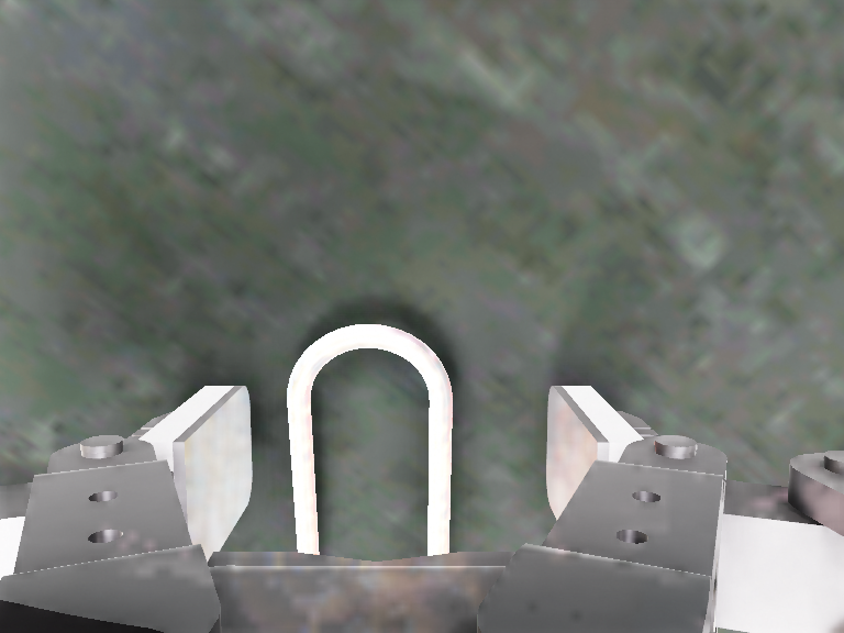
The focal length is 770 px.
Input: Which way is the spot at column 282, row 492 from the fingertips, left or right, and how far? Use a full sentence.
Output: The lateral move that lines the hand up with the spot at column 282, row 492 is 2.4 cm left.
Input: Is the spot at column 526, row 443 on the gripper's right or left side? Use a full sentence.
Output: The spot at column 526, row 443 is positioned to the gripper's right.
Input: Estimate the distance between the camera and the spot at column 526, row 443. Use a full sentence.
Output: The spot at column 526, row 443 lies at roughly 15.2 cm from the camera.
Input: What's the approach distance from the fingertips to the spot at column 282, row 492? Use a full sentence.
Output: The forward distance from the fingertips along the tool axis to the spot at column 282, row 492 is 1.6 cm.
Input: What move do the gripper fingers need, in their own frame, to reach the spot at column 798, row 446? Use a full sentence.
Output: To bring the fingertips to the spot at column 798, row 446, the gripper must move 7.9 cm right, 0.5 cm down and 1.4 cm forward.
